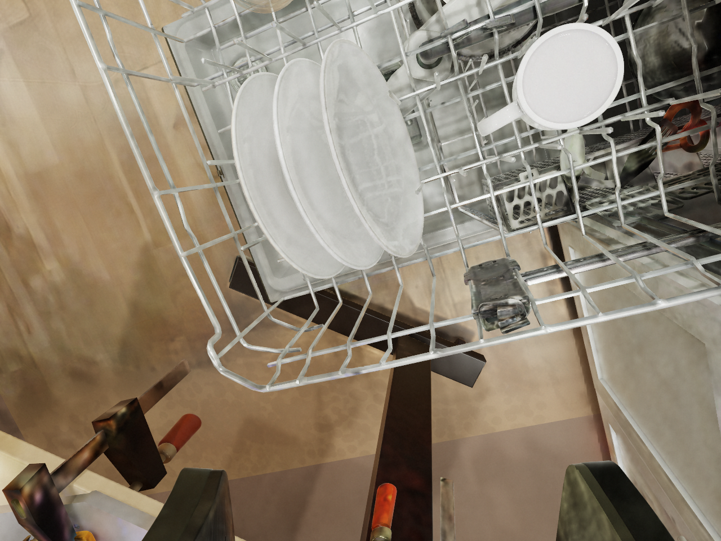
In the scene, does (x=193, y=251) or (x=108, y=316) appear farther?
(x=108, y=316)

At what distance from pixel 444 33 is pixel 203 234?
3.067 ft

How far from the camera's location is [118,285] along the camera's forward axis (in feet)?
4.226

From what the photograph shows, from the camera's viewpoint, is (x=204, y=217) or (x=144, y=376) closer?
(x=204, y=217)

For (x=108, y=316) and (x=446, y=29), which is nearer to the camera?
(x=446, y=29)

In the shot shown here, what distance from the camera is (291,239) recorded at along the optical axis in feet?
1.337

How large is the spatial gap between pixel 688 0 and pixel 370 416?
43.85 inches

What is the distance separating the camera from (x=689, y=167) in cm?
64.7

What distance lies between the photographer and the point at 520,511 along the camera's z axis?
1.274 m

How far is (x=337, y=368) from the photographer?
49.07 inches

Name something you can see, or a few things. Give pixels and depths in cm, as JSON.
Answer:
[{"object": "white plate", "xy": [366, 158], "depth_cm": 40.5}, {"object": "white cup", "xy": [579, 58], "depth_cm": 36.3}, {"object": "dishwasher rack", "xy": [433, 58], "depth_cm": 46.4}]

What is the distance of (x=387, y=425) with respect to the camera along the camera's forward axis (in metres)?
0.706

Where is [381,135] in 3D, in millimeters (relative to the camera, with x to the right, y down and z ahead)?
(21, -137, 451)

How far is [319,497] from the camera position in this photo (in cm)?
137.3

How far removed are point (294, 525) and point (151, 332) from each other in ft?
2.483

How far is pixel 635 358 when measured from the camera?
2.308ft

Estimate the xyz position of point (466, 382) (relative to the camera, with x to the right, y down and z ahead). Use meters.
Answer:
(0.262, 0.279, 1.100)

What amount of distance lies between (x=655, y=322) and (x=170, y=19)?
118.6 cm
